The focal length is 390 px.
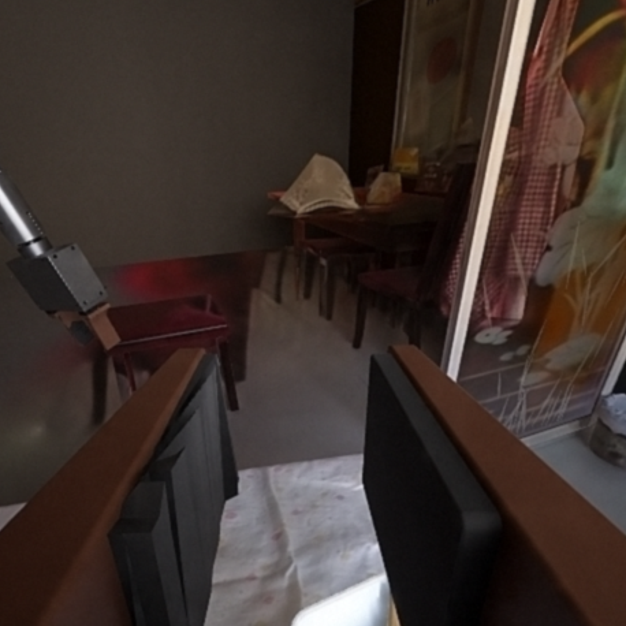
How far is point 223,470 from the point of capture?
0.061 m

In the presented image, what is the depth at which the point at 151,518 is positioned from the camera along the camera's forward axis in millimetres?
28

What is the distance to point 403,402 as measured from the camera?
0.148 ft

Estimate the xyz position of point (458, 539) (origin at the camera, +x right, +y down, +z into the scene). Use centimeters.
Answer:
(1.1, 1.8, 2.8)

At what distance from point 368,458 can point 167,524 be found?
0.039 meters

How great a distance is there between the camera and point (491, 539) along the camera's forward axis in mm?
28

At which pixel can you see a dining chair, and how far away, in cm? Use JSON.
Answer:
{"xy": [170, 315], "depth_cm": 170.9}

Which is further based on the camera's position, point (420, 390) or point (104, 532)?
point (420, 390)

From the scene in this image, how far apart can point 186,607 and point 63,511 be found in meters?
0.018

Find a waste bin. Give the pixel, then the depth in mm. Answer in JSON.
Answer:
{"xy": [621, 428], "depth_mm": 1408}

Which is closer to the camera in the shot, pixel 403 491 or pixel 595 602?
pixel 595 602

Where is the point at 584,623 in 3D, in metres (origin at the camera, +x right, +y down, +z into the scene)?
(0.015, 0.017, 0.020)

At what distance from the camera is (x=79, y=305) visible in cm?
53.1

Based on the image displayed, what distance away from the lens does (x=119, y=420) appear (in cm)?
3.9

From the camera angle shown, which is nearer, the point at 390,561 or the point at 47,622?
the point at 47,622

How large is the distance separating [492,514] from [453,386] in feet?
0.068

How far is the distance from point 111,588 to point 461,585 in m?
0.027

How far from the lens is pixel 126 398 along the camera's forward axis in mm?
1538

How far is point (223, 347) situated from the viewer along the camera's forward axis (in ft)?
5.395
